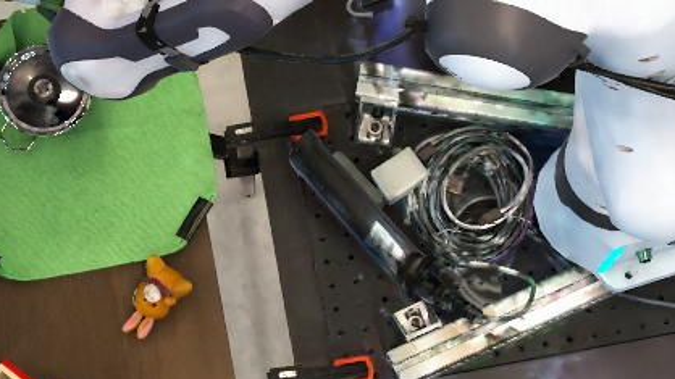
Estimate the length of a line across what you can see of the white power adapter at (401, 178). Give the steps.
True size ≈ 4.0 cm
Endpoints: (389, 159), (410, 191)
Size in pixels = √((410 − 389)² + (191 − 159)²) = 38 px
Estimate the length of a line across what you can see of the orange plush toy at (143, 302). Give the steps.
True size ≈ 8.1 cm
Endpoints: (122, 328), (173, 269)
Size in pixels = √((173 − 122)² + (328 − 269)²) = 78 px
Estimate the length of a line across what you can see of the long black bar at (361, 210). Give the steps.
True size ≈ 23.8 cm
Endpoints: (298, 139), (452, 312)
Size in pixels = √((452 − 298)² + (312 − 139)²) = 232 px
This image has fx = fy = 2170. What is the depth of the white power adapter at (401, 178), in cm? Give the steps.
Depth = focal length × true size / size in pixels = 2170 × 4.0 / 38 = 228.4 cm
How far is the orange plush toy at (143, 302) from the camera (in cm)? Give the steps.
Depth = focal length × true size / size in pixels = 2170 × 8.1 / 78 = 225.3 cm
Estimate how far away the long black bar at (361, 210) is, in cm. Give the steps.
Depth = focal length × true size / size in pixels = 2170 × 23.8 / 232 = 222.6 cm
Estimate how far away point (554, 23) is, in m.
1.548
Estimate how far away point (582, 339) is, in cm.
222.3
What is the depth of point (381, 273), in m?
2.242
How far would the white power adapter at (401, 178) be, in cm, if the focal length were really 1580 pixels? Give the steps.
Depth = focal length × true size / size in pixels = 1580 × 4.0 / 38 = 166.3 cm
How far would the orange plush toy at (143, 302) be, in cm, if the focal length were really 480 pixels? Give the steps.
Depth = focal length × true size / size in pixels = 480 × 8.1 / 78 = 49.8 cm
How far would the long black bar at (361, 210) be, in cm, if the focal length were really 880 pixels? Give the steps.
Depth = focal length × true size / size in pixels = 880 × 23.8 / 232 = 90.3 cm
